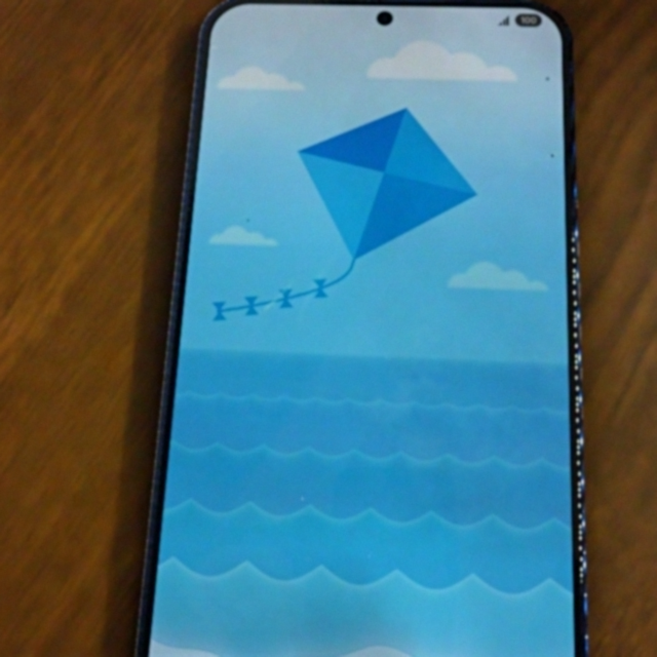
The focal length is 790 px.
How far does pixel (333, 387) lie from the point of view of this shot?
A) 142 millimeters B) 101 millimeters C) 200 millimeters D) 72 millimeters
A)
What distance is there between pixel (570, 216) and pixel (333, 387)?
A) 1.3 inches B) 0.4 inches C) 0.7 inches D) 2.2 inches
D)
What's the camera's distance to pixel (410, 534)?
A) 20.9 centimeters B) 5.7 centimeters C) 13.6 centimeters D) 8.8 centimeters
C)
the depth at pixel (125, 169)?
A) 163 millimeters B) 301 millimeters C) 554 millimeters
A)
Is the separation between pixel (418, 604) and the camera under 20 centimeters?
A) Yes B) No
A)
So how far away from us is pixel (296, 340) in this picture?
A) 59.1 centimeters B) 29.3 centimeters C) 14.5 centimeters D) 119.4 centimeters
C)
